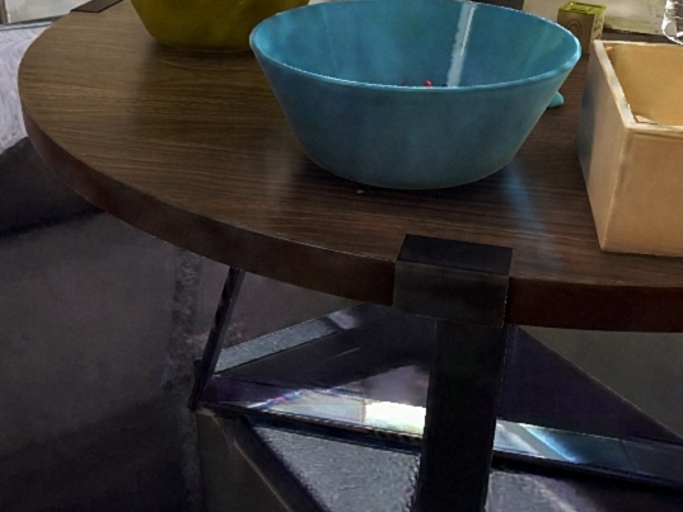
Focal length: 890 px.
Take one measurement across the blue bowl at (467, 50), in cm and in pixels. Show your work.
Real size ≈ 14.1 cm
Opposite edges: (273, 93), (555, 93)
Apparent size = 555 − 273 = 282 px
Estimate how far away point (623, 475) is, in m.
0.876
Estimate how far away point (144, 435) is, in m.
1.410
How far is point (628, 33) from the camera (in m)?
0.731
